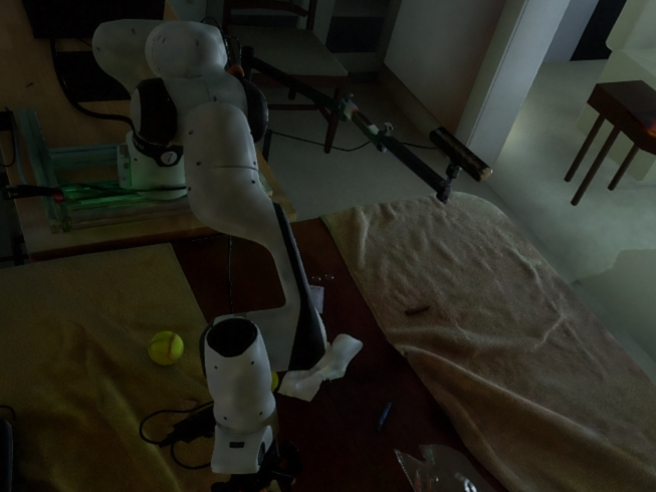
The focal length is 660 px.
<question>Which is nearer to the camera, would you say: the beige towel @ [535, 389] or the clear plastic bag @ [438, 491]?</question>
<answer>The clear plastic bag.</answer>
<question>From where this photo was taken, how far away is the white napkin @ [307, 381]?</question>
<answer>1.27 m.</answer>
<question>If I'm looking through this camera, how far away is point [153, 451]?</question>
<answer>1.13 m.</answer>
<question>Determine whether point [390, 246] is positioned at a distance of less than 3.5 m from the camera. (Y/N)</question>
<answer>Y.</answer>
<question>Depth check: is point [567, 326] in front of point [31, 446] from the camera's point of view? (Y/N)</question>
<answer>N.</answer>
